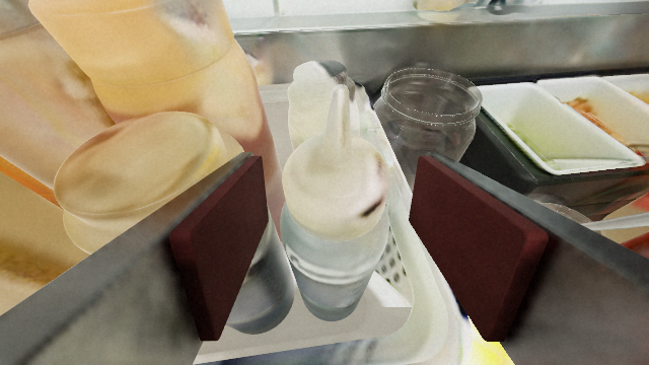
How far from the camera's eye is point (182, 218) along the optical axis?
36mm

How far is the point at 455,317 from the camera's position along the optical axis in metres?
0.113

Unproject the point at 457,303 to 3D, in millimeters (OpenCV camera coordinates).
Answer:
(66, 60, 114)

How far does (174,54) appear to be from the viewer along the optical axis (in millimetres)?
85

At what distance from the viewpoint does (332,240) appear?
0.085 meters

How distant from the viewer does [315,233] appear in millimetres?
83

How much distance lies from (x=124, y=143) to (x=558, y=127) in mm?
371

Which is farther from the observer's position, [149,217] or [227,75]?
[227,75]

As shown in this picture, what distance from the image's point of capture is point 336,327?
18.9cm

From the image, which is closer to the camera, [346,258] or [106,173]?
[106,173]

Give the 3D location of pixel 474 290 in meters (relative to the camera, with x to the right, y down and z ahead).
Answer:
(0.029, 0.021, 0.044)

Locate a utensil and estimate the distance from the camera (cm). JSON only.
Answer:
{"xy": [628, 220], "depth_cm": 17.0}

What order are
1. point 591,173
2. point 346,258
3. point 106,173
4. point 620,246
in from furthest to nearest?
point 591,173, point 346,258, point 106,173, point 620,246

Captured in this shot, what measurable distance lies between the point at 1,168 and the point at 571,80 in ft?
1.763

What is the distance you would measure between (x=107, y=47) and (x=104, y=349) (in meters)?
0.096

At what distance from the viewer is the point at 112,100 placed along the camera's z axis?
0.094m

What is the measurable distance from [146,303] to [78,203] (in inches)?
2.09

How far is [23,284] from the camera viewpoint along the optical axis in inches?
4.00
